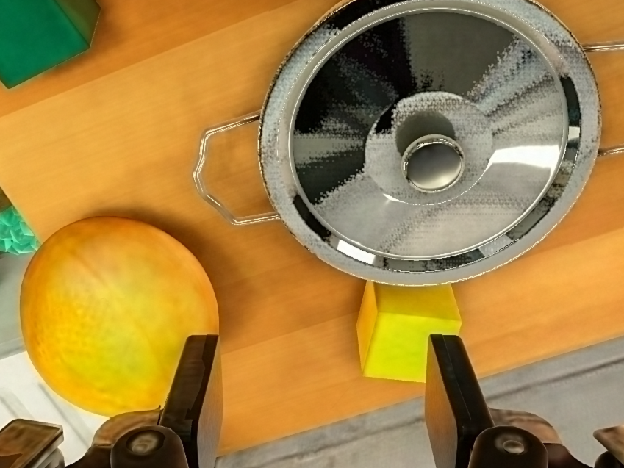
Is the small steel pan seen at <614, 45> farther from the camera than point <611, 364>? Yes or no? no
between the steel lid seen at <351, 130> and point <66, 159> which is further from camera point <66, 159>
What's the depth of point <77, 366> in this frame? 0.232 m
How far into the scene is point <345, 113>, counting from the camera? 0.215 m
How far does point <242, 422> lie from the point of view of this shot? 0.325 m
Could you tell me how far apart the small steel pan seen at <614, 45> and the steel lid seen at <351, 130> really are? 0.078 m
For this image, determine the depth of point <315, 219>. 0.236 m
